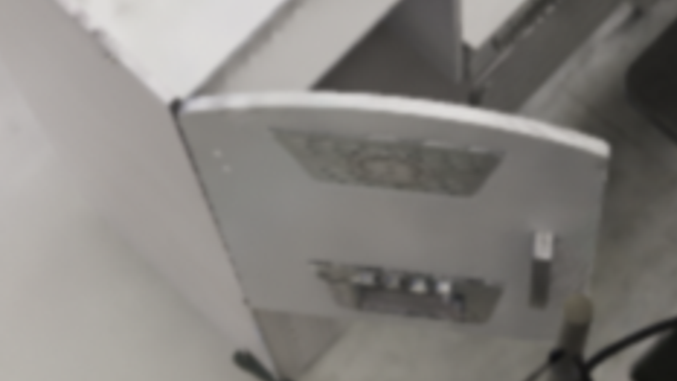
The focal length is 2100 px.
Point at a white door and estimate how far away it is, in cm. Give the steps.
Location: (376, 173)
Edges: (203, 187), (598, 235)
Span in the image = √((598 - 203)² + (235 - 187)²) = 398 px
Physical span ≈ 25.6 cm
Depth = focal length × physical span / span in the image = 2100 × 25.6 / 398 = 135.1 cm
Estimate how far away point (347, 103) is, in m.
1.196
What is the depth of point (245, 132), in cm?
126.7
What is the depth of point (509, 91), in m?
1.830
